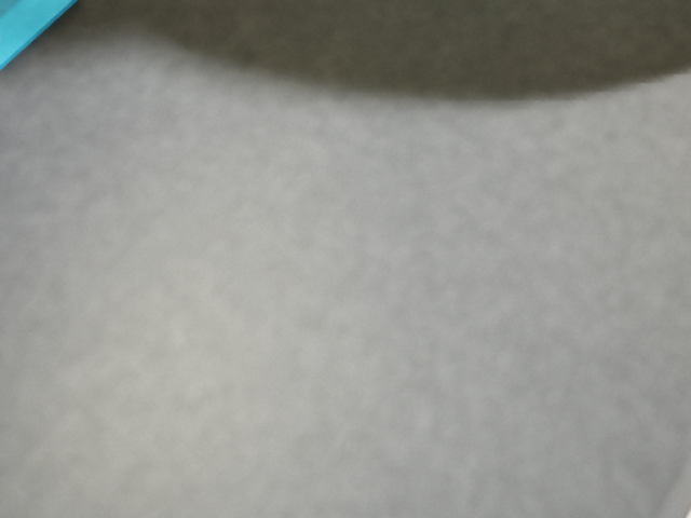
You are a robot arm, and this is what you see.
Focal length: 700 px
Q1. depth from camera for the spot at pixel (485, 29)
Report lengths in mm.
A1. 129 millimetres

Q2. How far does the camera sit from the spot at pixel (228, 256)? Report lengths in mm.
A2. 116 millimetres

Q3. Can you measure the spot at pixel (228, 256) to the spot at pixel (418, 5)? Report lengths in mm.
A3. 59 millimetres

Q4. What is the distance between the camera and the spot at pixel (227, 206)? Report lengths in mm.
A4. 119 millimetres

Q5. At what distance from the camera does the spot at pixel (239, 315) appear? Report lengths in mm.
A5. 113 millimetres

